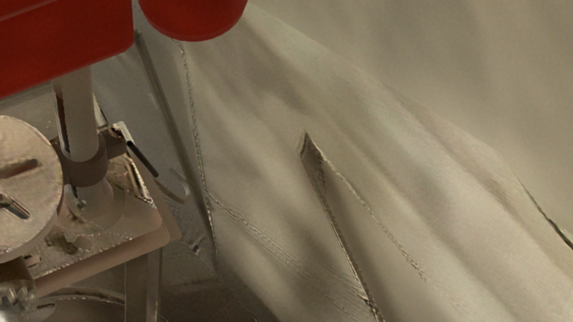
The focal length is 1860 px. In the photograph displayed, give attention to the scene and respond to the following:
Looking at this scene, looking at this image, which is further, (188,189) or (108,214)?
(188,189)

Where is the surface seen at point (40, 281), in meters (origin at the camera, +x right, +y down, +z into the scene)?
(-0.317, 0.155, 2.397)

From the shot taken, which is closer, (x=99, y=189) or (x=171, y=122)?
(x=99, y=189)

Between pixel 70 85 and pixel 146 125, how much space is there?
3.562ft

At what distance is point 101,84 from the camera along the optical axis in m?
3.23

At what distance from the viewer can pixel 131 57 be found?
9.914 ft

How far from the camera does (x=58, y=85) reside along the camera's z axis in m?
2.15

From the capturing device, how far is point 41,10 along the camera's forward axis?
6.354 ft

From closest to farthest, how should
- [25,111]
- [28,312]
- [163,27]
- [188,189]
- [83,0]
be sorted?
[83,0] < [163,27] < [28,312] < [25,111] < [188,189]

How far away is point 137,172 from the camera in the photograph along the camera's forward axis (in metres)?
2.47

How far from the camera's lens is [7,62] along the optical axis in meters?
1.99

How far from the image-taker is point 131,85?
3.12 metres

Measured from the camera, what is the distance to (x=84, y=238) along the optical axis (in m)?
2.42

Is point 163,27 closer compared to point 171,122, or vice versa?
point 163,27

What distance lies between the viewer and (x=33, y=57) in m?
2.00

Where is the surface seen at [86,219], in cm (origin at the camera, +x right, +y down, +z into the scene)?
(-26.1, 7.6, 242.1)

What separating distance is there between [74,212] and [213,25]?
0.43 metres

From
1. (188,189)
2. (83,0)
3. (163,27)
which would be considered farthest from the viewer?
(188,189)

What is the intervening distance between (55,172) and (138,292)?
627mm

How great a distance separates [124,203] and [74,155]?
175 millimetres

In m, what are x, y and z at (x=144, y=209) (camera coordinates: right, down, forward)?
(-0.187, 0.063, 2.445)

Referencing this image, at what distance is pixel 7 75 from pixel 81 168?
0.31 meters

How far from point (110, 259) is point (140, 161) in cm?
13.5
